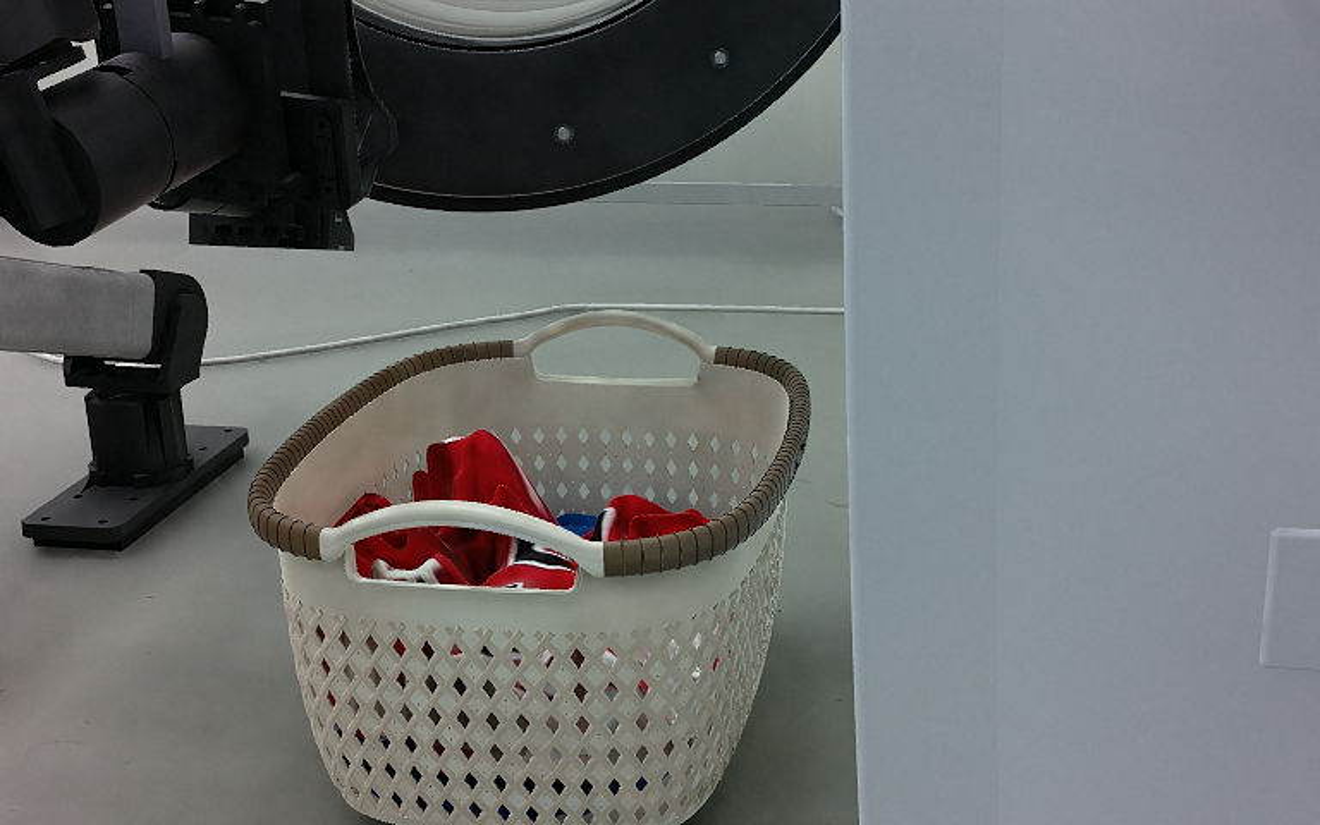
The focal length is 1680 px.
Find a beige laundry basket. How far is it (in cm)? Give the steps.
Pixel: (736, 581)
Edges: (282, 567), (782, 567)
Size in pixels = 782 - 282 = 500 px
Physical size ≈ 22.2 cm
Depth = focal length * physical size / size in pixels = 1680 * 22.2 / 500 = 74.6 cm
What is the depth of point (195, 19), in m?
0.708
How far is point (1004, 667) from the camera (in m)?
0.463
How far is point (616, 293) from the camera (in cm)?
167.9
